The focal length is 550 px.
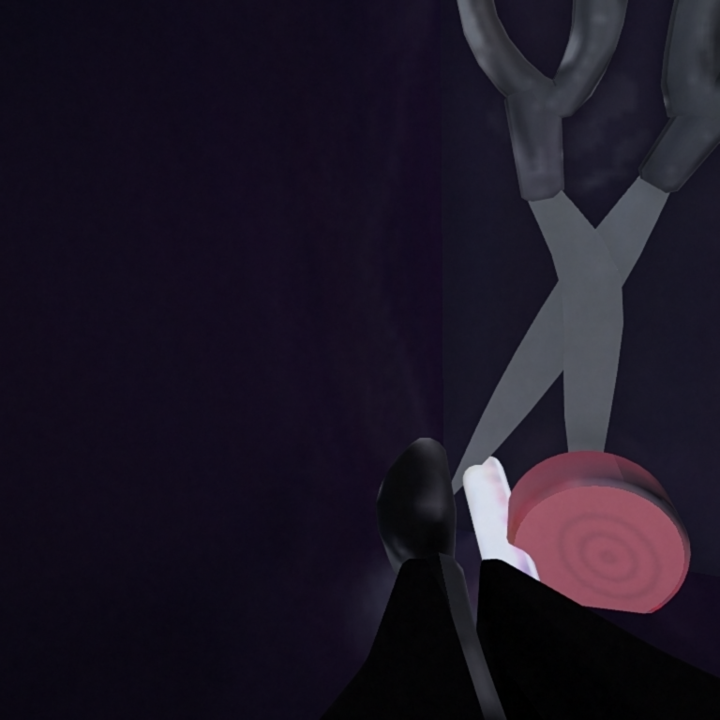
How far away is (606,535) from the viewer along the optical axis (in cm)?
14.8

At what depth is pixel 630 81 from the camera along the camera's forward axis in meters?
0.139

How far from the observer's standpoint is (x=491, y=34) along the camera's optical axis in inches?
5.41

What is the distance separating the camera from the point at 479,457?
0.177 metres

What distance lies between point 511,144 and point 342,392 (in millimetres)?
94

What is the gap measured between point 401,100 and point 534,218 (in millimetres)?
55

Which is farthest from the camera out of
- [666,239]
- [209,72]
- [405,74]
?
[666,239]

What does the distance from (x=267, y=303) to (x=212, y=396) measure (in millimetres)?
17

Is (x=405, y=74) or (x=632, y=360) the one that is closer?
(x=405, y=74)

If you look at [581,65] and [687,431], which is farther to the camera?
[687,431]

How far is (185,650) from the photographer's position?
0.207 ft

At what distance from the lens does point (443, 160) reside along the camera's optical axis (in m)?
0.160

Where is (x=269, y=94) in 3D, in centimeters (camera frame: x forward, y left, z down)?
(7.3, 1.2, -3.5)

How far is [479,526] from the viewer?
0.164m

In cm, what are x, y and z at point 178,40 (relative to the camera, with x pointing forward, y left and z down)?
(5.6, 1.8, -3.2)

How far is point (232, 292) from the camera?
0.067 m

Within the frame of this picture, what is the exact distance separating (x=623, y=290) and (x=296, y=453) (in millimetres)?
112
